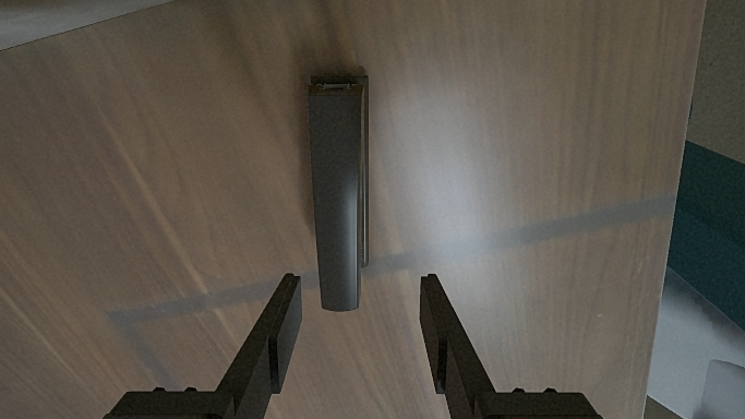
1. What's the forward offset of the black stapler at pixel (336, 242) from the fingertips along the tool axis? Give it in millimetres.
54 mm
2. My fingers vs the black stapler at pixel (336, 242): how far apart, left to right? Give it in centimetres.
left 1.6 cm
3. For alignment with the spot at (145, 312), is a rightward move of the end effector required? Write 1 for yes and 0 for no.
0
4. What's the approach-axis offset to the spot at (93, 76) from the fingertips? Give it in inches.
3.4 in
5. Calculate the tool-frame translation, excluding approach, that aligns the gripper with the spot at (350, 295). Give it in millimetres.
left 8 mm / down 38 mm
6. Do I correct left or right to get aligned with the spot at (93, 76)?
left
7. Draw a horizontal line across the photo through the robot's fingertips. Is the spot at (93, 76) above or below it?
above
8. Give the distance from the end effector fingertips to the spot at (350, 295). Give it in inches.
2.9 in
